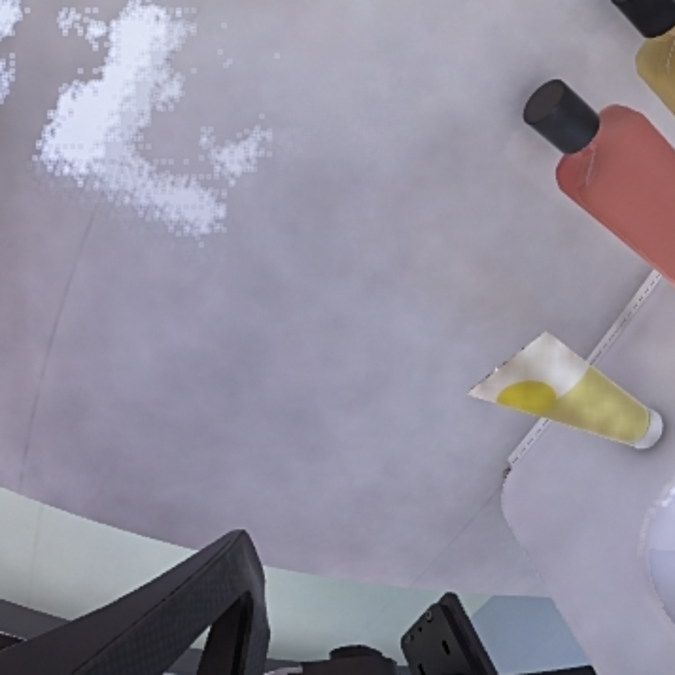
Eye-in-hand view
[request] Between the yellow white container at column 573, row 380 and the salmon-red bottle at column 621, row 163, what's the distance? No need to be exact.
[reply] about 0.13 metres
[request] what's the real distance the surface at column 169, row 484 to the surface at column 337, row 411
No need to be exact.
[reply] about 0.15 metres
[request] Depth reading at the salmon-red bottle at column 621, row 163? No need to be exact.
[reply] about 0.26 metres
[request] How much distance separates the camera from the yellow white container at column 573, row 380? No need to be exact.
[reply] about 0.28 metres
